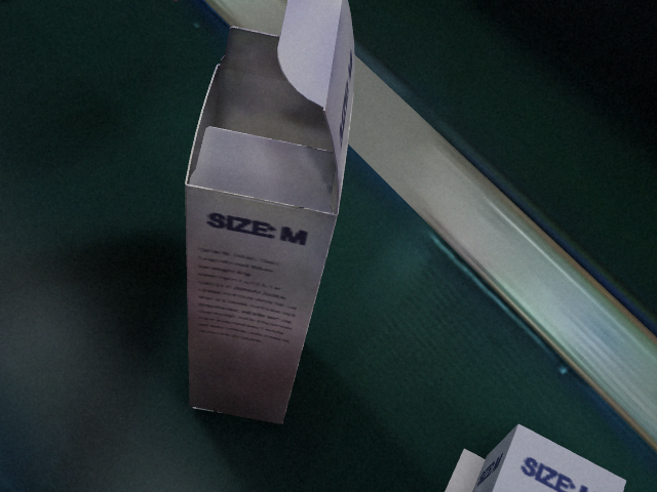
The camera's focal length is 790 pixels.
Hey, which is nearer the camera, the open topped carton near (268, 276) or the spot at pixel (479, 232)? The open topped carton near (268, 276).
What's the distance to the spot at pixel (434, 357) from the camera position? 406 millimetres.
Tell me the distance from the camera to the spot at pixel (436, 79). 518 millimetres.
dist the open topped carton near (268, 276) to the spot at pixel (119, 284)? 163 millimetres.
Give me the depth of the spot at pixel (13, 253). 404 millimetres.
